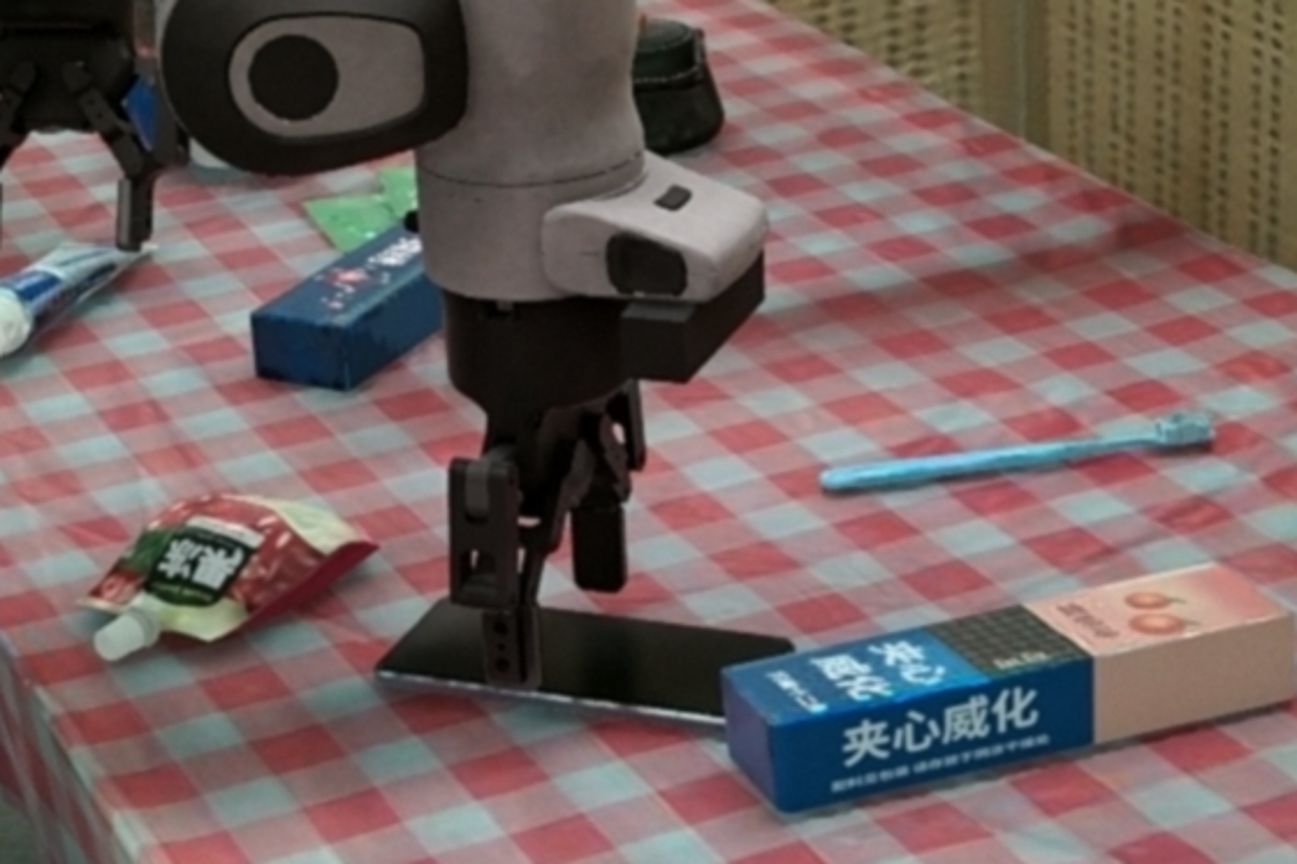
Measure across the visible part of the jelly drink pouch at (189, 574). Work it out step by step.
Real size ≈ 11.7 cm
Edge pixels: (95, 609), (344, 518)
Size in pixels = √((344 - 95)² + (609 - 518)²) = 265 px
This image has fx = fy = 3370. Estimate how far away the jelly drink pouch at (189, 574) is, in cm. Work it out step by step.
Distance from the camera = focal length × real size / size in pixels = 3370 × 11.7 / 265 = 148.8 cm
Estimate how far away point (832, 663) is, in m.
1.29
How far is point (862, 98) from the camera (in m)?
2.05
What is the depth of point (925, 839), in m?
1.25
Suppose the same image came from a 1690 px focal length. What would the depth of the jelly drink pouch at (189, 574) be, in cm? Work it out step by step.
Distance from the camera = focal length × real size / size in pixels = 1690 × 11.7 / 265 = 74.6 cm
